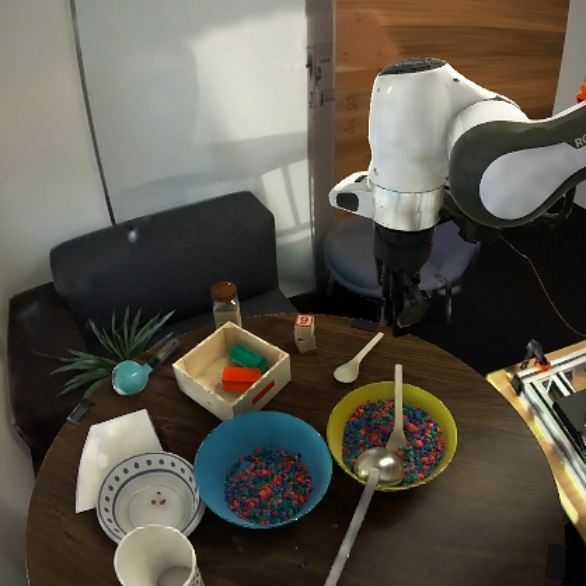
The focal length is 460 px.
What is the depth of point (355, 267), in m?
2.04
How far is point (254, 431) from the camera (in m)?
0.60
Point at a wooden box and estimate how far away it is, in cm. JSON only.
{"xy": [212, 352], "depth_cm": 74.1}
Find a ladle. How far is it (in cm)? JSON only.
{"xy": [380, 467], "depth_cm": 51.3}
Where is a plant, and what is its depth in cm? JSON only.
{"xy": [97, 373], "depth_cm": 127.0}
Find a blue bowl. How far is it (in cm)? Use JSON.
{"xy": [281, 436], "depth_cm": 60.1}
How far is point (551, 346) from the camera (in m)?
2.16
